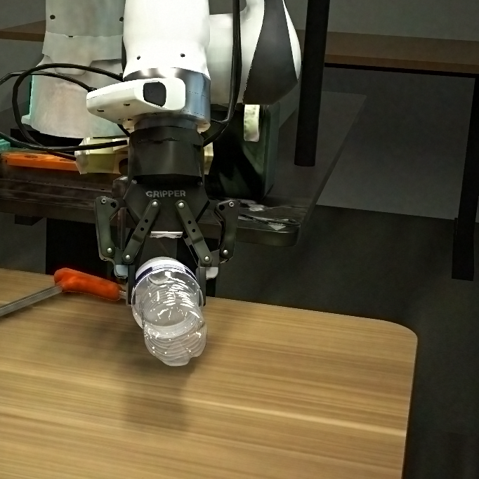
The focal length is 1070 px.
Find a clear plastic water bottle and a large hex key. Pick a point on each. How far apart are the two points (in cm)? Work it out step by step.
Clear plastic water bottle: pixel (179, 336), depth: about 91.5 cm
Large hex key: pixel (84, 286), depth: about 124.7 cm
Offset across the image: about 9.4 cm
Depth offset = 124.7 - 91.5 = 33.2 cm
Distance = sqrt(offset across the image^2 + depth offset^2) = sqrt(9.4^2 + 33.2^2) = 34.5 cm
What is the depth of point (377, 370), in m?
1.070
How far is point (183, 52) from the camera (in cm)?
103.7
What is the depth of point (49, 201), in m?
1.356
